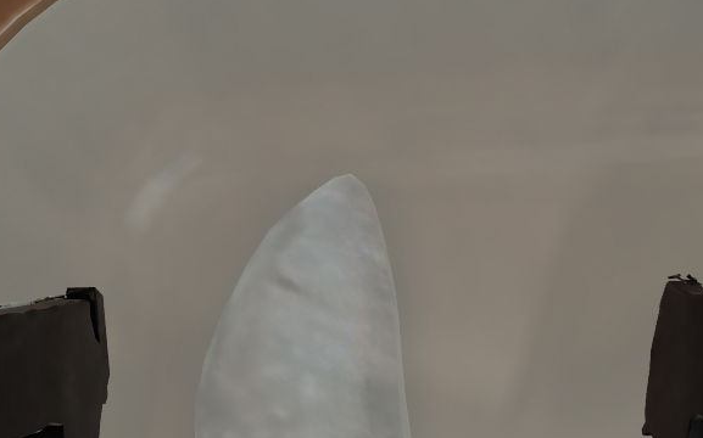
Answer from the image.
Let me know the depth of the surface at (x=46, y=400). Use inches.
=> Roughly 2.7in.
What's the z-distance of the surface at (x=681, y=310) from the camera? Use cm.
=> Roughly 7.4cm.
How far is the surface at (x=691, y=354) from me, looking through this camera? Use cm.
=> Roughly 7.2cm.
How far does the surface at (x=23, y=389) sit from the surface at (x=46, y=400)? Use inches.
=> Roughly 0.2in.
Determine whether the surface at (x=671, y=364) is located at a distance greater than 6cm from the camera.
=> Yep.
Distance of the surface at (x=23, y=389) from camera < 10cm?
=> Yep.
